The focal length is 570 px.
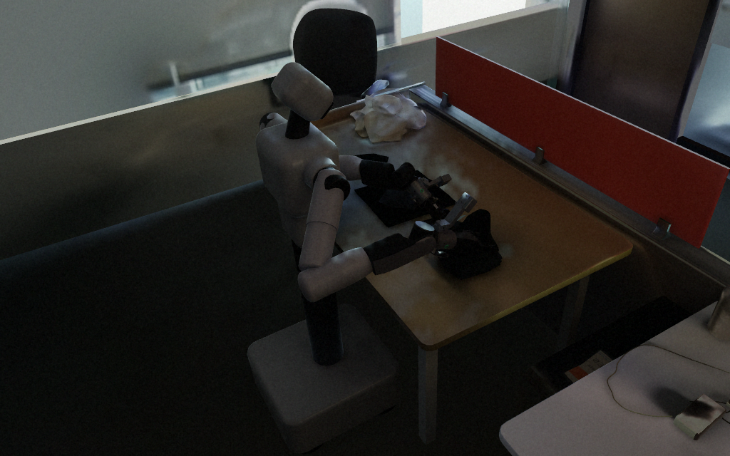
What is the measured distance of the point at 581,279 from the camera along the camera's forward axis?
7.219 feet

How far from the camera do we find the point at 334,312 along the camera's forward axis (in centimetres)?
215.7

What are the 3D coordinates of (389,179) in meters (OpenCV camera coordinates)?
(0.088, -0.174, 2.021)

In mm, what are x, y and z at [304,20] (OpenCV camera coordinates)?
(-360, -1227, 3344)

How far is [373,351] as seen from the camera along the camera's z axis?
2339 mm

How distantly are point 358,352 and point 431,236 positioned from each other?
97.0 centimetres

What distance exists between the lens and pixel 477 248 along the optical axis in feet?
5.520

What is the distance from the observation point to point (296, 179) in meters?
1.672

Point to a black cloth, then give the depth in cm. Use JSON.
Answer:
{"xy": [495, 257], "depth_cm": 195.3}

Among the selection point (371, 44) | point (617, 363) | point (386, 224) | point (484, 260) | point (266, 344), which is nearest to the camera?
point (617, 363)

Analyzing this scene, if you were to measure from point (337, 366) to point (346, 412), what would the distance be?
0.598 ft

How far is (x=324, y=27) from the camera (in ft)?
10.946

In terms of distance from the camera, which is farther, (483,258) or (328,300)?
(328,300)

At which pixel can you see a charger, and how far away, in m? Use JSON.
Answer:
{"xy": [694, 422], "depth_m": 1.414}

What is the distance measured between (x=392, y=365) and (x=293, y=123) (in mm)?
1089

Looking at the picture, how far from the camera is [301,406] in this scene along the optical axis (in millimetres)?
2148

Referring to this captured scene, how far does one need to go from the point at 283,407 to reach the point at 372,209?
0.844 meters

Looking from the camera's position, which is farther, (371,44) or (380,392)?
(371,44)

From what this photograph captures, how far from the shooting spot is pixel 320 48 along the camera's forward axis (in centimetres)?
341.5
